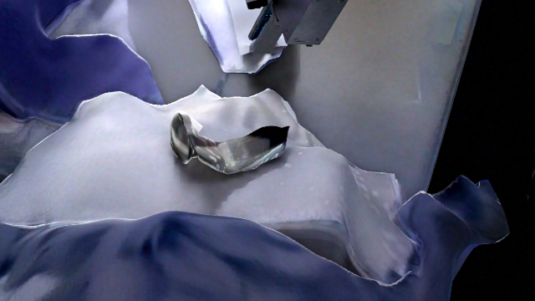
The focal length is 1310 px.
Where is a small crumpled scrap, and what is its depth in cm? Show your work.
Position in the image: (248, 159)
Endpoints: (170, 137), (281, 153)
Size in pixels = √((281 − 170)² + (153 − 137)²) = 112 px
True size ≈ 12.7 cm
Depth = focal length × true size ÷ size in pixels = 1310 × 12.7 ÷ 112 = 148.5 cm
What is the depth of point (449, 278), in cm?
148.5
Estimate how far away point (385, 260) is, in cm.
146.0
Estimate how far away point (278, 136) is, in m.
1.489
